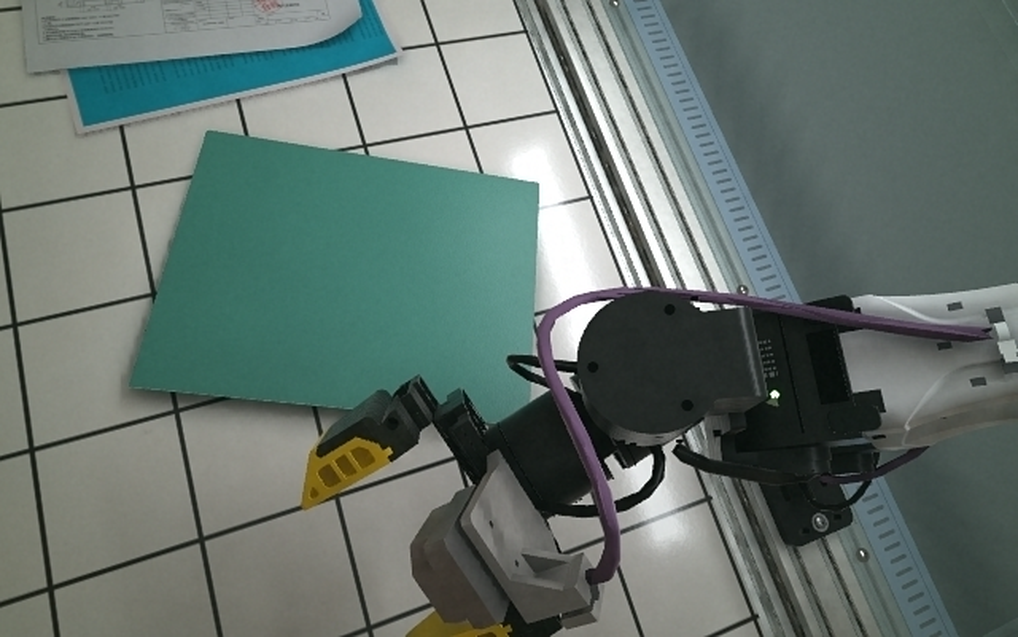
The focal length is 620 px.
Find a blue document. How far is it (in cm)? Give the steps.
Position in the image: (128, 96)
Opposite edges: (68, 102), (389, 28)
Span in pixels = sqrt((389 - 68)^2 + (102 - 28)^2) = 329 px
Real span ≈ 29.7 cm
Distance from the camera = focal length * real span / span in pixels = 620 * 29.7 / 329 = 56.0 cm
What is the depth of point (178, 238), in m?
0.514
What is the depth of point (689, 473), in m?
0.544
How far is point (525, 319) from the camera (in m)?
0.544
